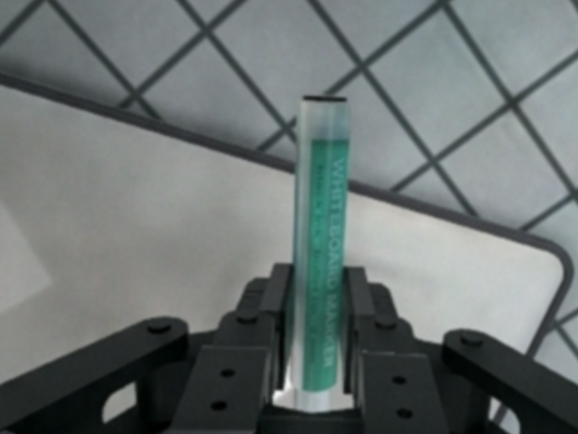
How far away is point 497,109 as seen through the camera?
199 millimetres

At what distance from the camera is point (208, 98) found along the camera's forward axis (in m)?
0.21

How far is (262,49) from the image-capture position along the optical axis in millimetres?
201

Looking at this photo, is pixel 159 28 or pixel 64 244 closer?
pixel 159 28

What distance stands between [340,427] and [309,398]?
82 millimetres

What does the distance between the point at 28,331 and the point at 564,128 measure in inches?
9.57

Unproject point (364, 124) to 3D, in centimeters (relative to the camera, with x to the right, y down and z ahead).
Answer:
(3.0, -3.7, 20.6)

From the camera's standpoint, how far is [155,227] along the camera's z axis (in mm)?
218

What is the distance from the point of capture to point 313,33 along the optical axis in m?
0.20

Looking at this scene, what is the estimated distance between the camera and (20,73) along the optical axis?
21.2cm

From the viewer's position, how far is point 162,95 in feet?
0.69

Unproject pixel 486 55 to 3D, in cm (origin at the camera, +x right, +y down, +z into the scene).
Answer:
(7.5, -6.1, 19.4)

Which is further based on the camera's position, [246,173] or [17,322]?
[17,322]

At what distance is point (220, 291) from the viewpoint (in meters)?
0.22

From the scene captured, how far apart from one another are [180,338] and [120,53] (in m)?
0.14

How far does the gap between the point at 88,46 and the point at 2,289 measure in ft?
0.36

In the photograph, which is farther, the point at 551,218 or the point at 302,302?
the point at 551,218
